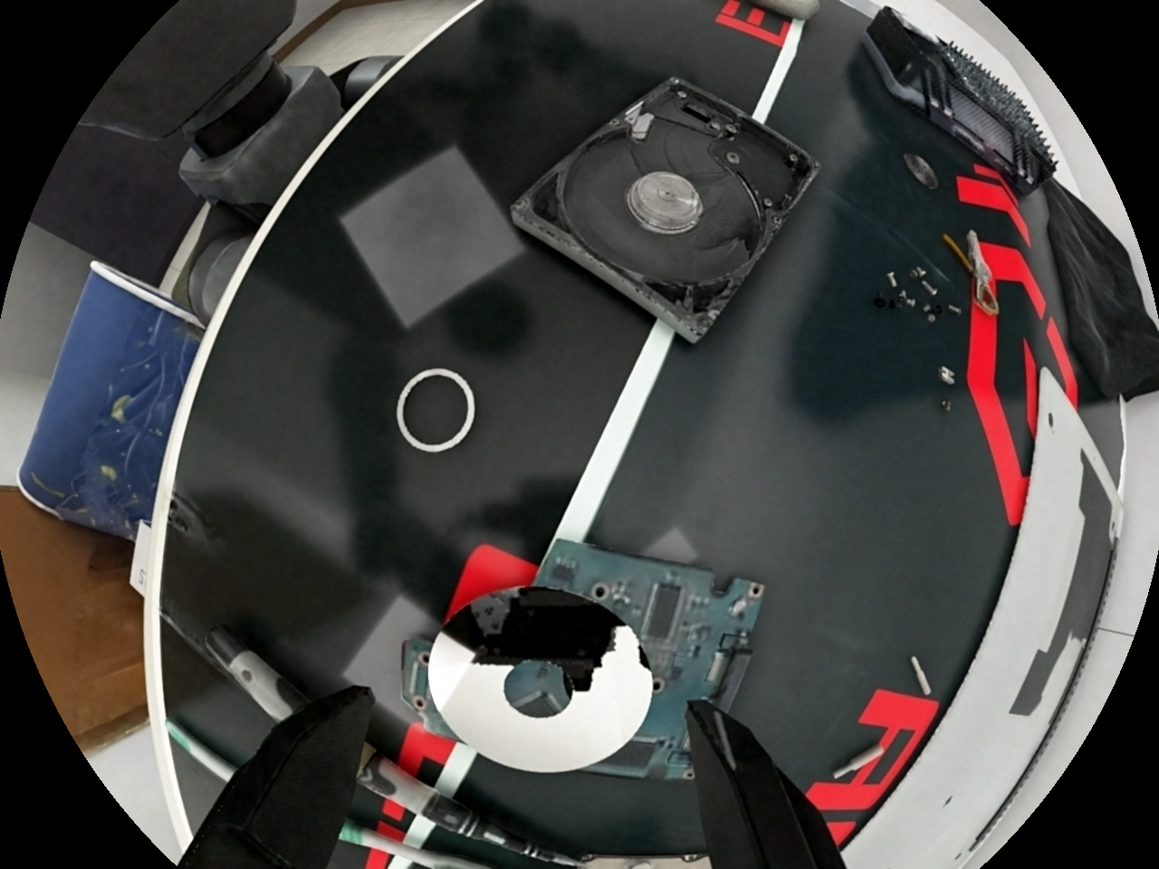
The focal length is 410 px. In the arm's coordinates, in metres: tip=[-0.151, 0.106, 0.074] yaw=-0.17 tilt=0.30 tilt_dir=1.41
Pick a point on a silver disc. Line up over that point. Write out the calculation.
Silver disc: at (611, 660)
Where the gripper would land: (534, 676)
Error right in the picture ~ 0.022 m
Error up in the picture ~ 0.006 m
Picture right, in the arm's axes = (cos(yaw), sin(yaw)) = (cos(-0.17), sin(-0.17)) = (0.986, -0.169)
Picture up, in the arm's axes = (-sin(yaw), cos(yaw)) = (0.169, 0.986)
Move = error right * picture right + error up * picture up = 0.022 * (0.986, -0.169) + 0.006 * (0.169, 0.986) = (0.023, 0.002) m
New position = tip + move = (-0.151, 0.106) + (0.023, 0.002) = (-0.128, 0.108) m
Length of the move = sqrt(0.023**2 + 0.002**2) = 0.023 m
Lined up to begin with (within 0.02 m)? 0.023 >= 0.02, so no
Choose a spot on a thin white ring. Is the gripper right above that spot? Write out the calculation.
Thin white ring: at (467, 430)
Where the gripper would land: (534, 676)
Error right in the picture ~ -0.017 m
Error up in the picture ~ 0.070 m
Picture right, in the arm's axes = (cos(yaw), sin(yaw)) = (cos(-0.17), sin(-0.17)) = (0.986, -0.169)
Picture up, in the arm's axes = (-sin(yaw), cos(yaw)) = (0.169, 0.986)
Move = error right * picture right + error up * picture up = -0.017 * (0.986, -0.169) + 0.070 * (0.169, 0.986) = (-0.005, 0.072) m
New position = tip + move = (-0.151, 0.106) + (-0.005, 0.072) = (-0.156, 0.178) m
Length of the move = sqrt((-0.005)**2 + 0.072**2) = 0.072 m
Lined up (within 0.02 m)? 0.072 >= 0.02, so no
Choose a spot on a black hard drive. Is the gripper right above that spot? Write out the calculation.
Black hard drive: at (708, 204)
Where the gripper would land: (534, 676)
Error right in the picture ~ 0.056 m
Error up in the picture ~ 0.146 m
Picture right, in the arm's axes = (cos(yaw), sin(yaw)) = (cos(-0.17), sin(-0.17)) = (0.986, -0.169)
Picture up, in the arm's axes = (-sin(yaw), cos(yaw)) = (0.169, 0.986)
Move = error right * picture right + error up * picture up = 0.056 * (0.986, -0.169) + 0.146 * (0.169, 0.986) = (0.080, 0.134) m
New position = tip + move = (-0.151, 0.106) + (0.080, 0.134) = (-0.071, 0.240) m
Length of the move = sqrt(0.080**2 + 0.134**2) = 0.156 m
Lined up (within 0.02 m)? 0.156 >= 0.02, so no
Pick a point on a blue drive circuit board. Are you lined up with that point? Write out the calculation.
Blue drive circuit board: at (686, 614)
Where the gripper would land: (534, 676)
Error right in the picture ~ 0.043 m
Error up in the picture ~ 0.019 m
Picture right, in the arm's axes = (cos(yaw), sin(yaw)) = (cos(-0.17), sin(-0.17)) = (0.986, -0.169)
Picture up, in the arm's axes = (-sin(yaw), cos(yaw)) = (0.169, 0.986)
Move = error right * picture right + error up * picture up = 0.043 * (0.986, -0.169) + 0.019 * (0.169, 0.986) = (0.046, 0.011) m
New position = tip + move = (-0.151, 0.106) + (0.046, 0.011) = (-0.105, 0.117) m
Length of the move = sqrt(0.046**2 + 0.011**2) = 0.047 m
Lined up (within 0.02 m)? 0.047 >= 0.02, so no
